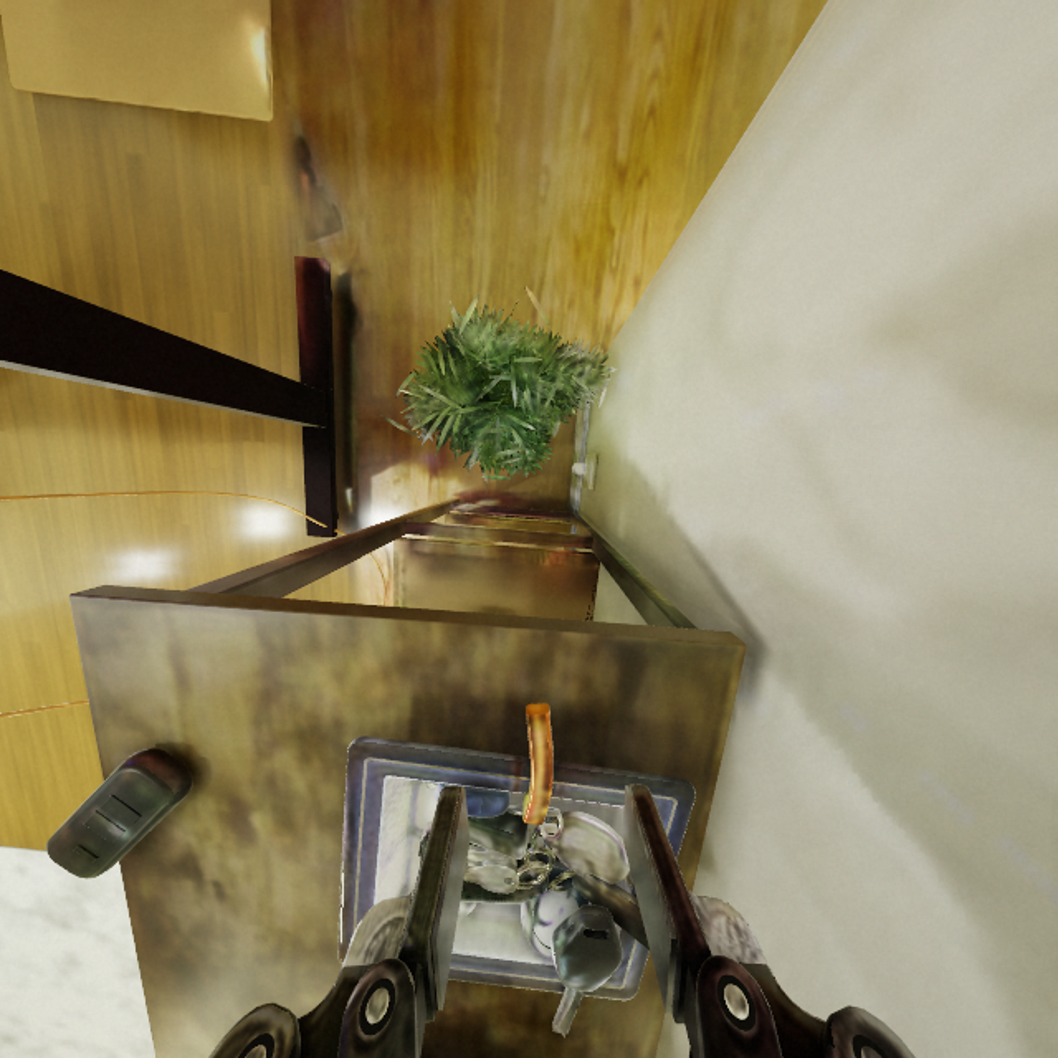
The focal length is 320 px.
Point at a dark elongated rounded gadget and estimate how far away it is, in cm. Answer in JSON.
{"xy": [134, 784], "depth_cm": 16.7}
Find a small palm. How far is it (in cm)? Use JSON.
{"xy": [463, 384], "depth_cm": 48.6}
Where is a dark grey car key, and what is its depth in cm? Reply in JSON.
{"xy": [589, 966], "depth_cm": 15.6}
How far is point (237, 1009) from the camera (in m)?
0.216
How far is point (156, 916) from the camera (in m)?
0.202
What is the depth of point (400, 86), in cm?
73.8
